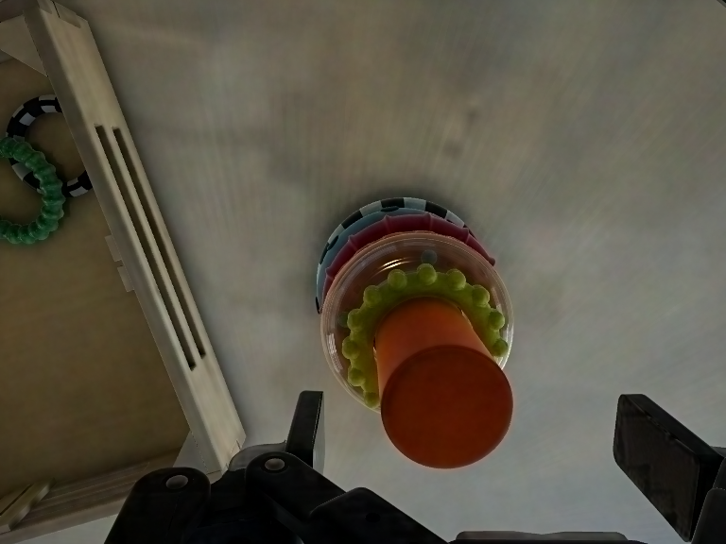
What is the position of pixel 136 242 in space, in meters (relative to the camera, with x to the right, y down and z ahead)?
(-0.124, -0.016, 0.290)

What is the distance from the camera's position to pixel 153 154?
1.079 ft

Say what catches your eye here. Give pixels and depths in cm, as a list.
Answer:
- lime green ring [358,321]: 20.8 cm
- checkered ring [51,104]: 31.0 cm
- orange rod [427,378]: 15.2 cm

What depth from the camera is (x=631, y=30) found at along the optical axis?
1.037 ft

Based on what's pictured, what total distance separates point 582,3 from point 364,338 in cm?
24.8

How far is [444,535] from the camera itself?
14.97 inches

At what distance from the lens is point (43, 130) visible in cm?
32.1

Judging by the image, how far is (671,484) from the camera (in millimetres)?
128

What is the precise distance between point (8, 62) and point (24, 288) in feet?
0.451

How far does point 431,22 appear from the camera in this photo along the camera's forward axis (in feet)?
1.033

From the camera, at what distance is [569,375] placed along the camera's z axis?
357 millimetres

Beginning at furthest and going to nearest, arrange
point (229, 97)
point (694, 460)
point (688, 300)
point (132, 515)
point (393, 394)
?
point (688, 300)
point (229, 97)
point (393, 394)
point (694, 460)
point (132, 515)

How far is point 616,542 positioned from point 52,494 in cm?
38.1

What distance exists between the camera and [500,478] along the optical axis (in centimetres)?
37.2

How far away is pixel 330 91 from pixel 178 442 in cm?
25.3

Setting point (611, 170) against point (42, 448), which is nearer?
point (611, 170)

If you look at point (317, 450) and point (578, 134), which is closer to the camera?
point (317, 450)

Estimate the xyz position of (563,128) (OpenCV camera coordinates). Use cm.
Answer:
(12.4, -8.8, 32.7)
